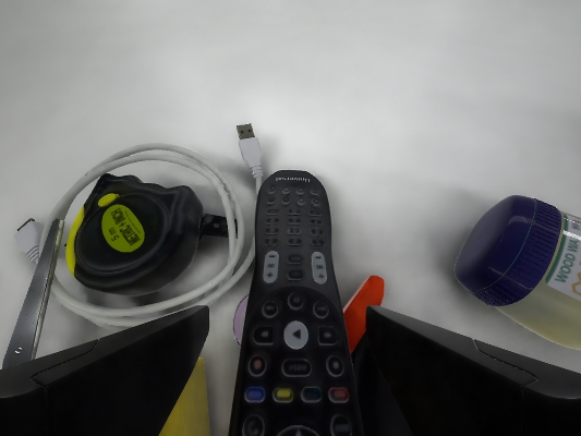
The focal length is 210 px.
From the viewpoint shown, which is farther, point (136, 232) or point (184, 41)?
point (184, 41)

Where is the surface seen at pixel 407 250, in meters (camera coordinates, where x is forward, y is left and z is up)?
(0.152, -0.083, -0.023)

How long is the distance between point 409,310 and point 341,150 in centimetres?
13.5

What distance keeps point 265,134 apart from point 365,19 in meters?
0.250

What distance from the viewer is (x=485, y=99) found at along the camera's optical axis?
22.1 cm

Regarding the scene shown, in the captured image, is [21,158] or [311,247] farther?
[21,158]

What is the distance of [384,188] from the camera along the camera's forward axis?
0.575 feet

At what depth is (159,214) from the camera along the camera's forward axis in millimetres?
128

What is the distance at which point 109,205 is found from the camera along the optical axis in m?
0.131

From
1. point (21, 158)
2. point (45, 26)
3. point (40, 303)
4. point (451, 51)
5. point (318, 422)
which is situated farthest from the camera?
point (45, 26)

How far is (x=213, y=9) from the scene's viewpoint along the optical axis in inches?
12.37

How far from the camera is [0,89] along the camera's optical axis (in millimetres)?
238

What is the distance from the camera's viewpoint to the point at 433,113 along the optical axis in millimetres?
213

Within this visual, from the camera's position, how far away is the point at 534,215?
117 mm

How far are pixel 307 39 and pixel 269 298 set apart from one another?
1.045 ft

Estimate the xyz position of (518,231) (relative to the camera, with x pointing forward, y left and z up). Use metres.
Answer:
(0.113, -0.119, -0.007)

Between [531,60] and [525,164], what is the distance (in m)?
0.169
